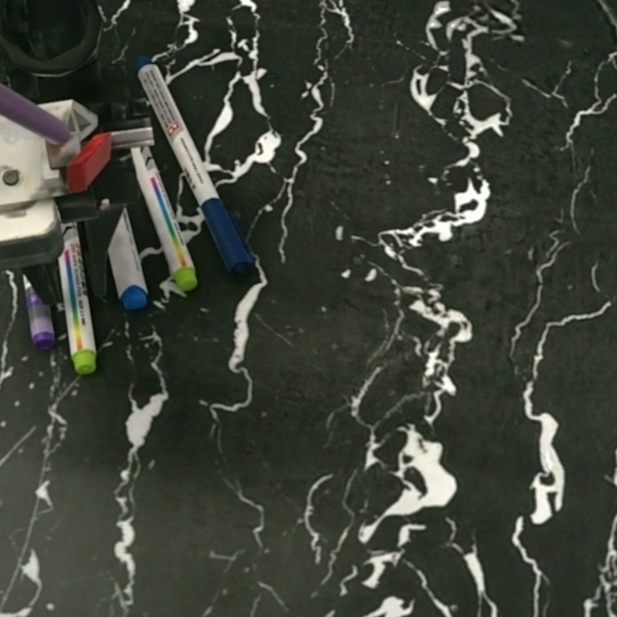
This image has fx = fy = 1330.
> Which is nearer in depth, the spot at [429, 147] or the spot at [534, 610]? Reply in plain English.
Of the spot at [534, 610] and the spot at [429, 147], the one nearer the lens is the spot at [534, 610].
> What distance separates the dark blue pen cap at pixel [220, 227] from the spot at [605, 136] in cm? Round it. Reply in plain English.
The segment joining the dark blue pen cap at pixel [220, 227] and the spot at [605, 136] has a length of 20 cm.
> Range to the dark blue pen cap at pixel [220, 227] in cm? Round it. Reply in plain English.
In this image, the depth of the dark blue pen cap at pixel [220, 227] is roughly 63 cm.
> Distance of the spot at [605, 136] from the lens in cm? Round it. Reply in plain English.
From the lens, the spot at [605, 136] is about 68 cm away.
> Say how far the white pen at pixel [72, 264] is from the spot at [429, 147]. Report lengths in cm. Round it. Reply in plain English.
The spot at [429, 147] lies at a distance from the white pen at pixel [72, 264] of about 19 cm.
